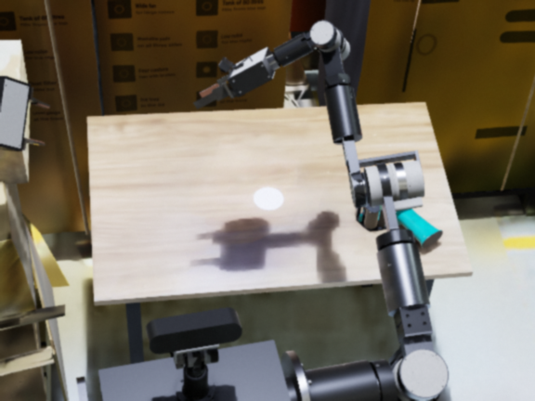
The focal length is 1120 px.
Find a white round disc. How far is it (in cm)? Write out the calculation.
Pixel: (270, 198)
Opposite edges: (253, 199), (283, 199)
Size in pixels = 283 - 253 = 30 px
Real size ≈ 7.5 cm
Distance = focal length · real size / size in pixels = 1120 · 7.5 / 30 = 280.0 cm
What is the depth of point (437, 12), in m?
3.14
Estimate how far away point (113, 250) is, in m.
2.71
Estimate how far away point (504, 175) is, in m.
3.75
